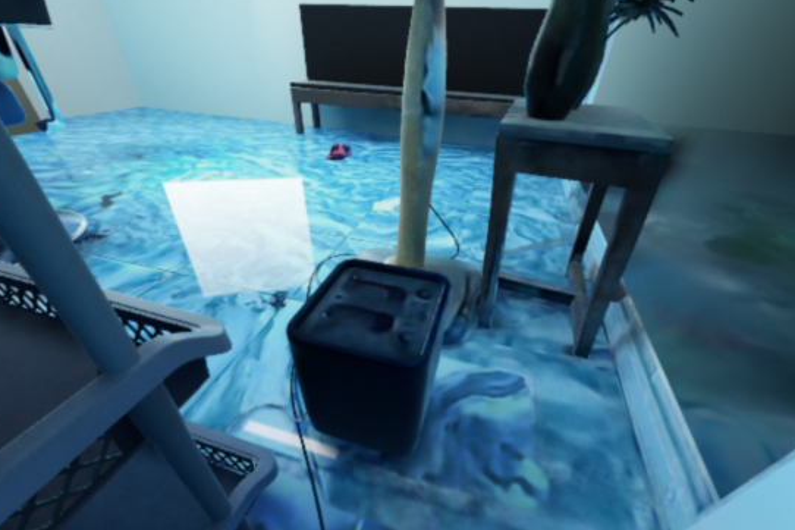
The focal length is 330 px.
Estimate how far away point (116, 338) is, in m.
0.23
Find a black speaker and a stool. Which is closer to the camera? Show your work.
Black speaker: pixel (371, 370), depth ≈ 43.3 cm
Stool: pixel (584, 141), depth ≈ 52.9 cm
Compare the depths: 43.3 < 52.9
Closer: black speaker
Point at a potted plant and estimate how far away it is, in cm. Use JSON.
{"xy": [569, 8], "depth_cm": 50.0}
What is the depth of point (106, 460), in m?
0.26
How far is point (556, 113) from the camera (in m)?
0.58
